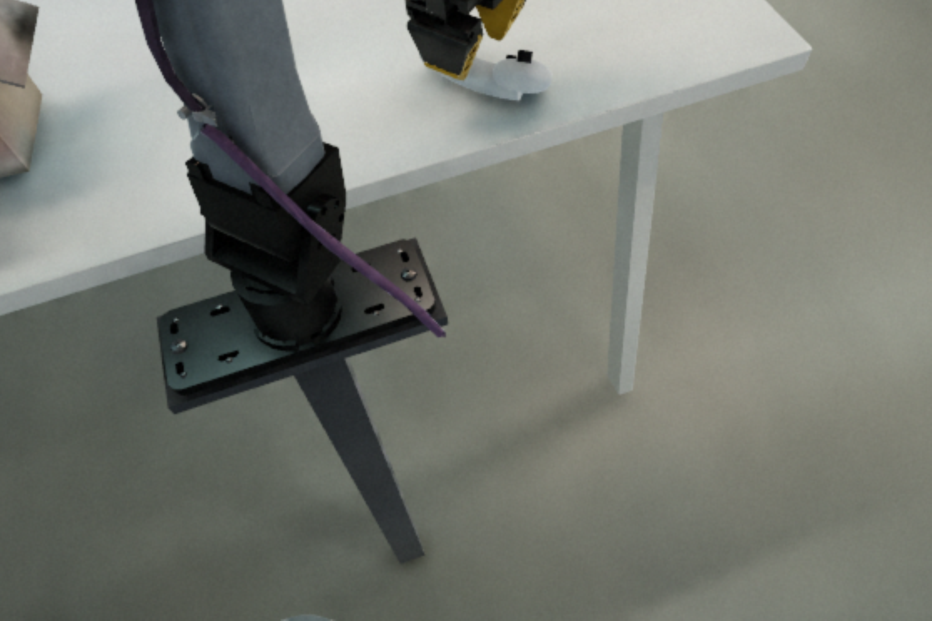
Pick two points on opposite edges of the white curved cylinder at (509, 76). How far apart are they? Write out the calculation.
Real size ≈ 8.7 cm
Endpoints: (459, 84), (550, 70)
Apparent size = √((550 − 459)² + (84 − 70)²) = 92 px
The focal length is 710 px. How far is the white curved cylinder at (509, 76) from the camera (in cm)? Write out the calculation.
Depth = focal length × real size ÷ apparent size = 710 × 8.7 ÷ 92 = 67.1 cm
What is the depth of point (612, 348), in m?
1.25
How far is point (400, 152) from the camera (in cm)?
63.4
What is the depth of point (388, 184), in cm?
62.6
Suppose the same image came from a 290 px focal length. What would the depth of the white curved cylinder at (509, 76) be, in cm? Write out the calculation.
Depth = focal length × real size ÷ apparent size = 290 × 8.7 ÷ 92 = 27.4 cm
